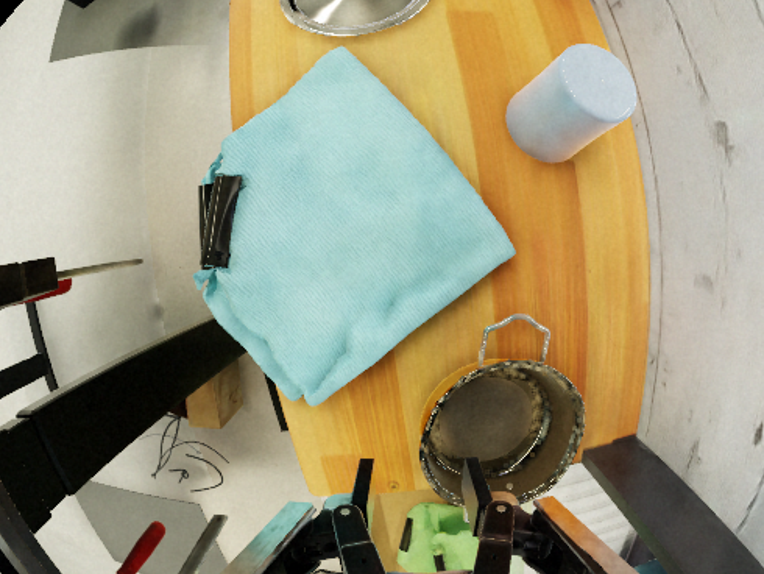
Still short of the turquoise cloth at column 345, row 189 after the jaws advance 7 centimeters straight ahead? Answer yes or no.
No.

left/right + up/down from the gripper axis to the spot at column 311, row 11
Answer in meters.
Left: 0.064 meters, then up: 0.266 meters.

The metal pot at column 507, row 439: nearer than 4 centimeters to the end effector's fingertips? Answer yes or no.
No.

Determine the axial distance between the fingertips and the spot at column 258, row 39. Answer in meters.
0.039 meters.

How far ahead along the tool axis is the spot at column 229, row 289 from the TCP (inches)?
0.8 inches.

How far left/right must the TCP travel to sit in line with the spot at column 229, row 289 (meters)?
Left: 0.100 meters.

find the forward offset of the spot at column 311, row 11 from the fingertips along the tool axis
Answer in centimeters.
3.7 centimeters.

